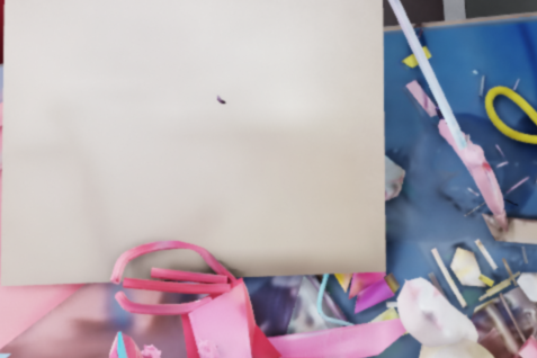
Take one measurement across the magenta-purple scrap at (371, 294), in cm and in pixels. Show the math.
Physical size: about 4.2 cm
Endpoints: (355, 302), (388, 286)
Size in the image = sqrt((388 - 355)^2 + (302 - 286)^2) = 37 px
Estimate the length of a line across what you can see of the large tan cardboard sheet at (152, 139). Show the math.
Physical size: about 42.7 cm
Endpoints: (2, 141), (383, 137)
Size in the image = sqrt((383 - 2)^2 + (141 - 137)^2) = 381 px
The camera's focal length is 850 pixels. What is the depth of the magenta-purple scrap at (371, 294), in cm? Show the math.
Distance = focal length * physical size / size in the image = 850 * 4.2 / 37 = 96.5 cm
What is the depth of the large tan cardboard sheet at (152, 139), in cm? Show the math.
Distance = focal length * physical size / size in the image = 850 * 42.7 / 381 = 95.3 cm
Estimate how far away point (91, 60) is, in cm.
94.8
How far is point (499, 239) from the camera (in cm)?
100.7
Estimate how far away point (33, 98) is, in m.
0.944
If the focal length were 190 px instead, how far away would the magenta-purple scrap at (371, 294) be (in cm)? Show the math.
Distance = focal length * physical size / size in the image = 190 * 4.2 / 37 = 21.6 cm
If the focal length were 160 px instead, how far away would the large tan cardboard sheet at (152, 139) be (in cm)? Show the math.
Distance = focal length * physical size / size in the image = 160 * 42.7 / 381 = 17.9 cm
